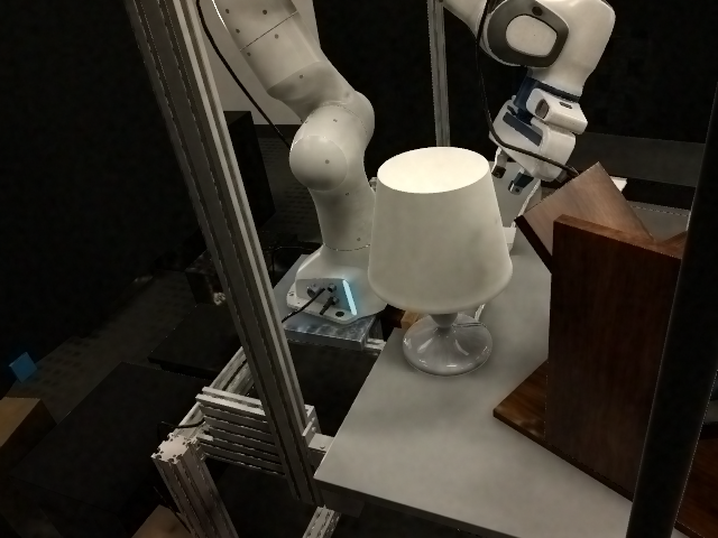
pixel column 45, row 532 camera range: 170 centimetres
less depth (pixel column 217, row 342 vs the table lamp at column 427, row 216): the table lamp at column 427, row 216
pixel column 117, row 348 camera depth: 239 centimetres
camera distance difference pixel column 160, row 197 vs pixel column 427, row 295: 92 centimetres
depth to pixel column 399, row 172: 70 centimetres
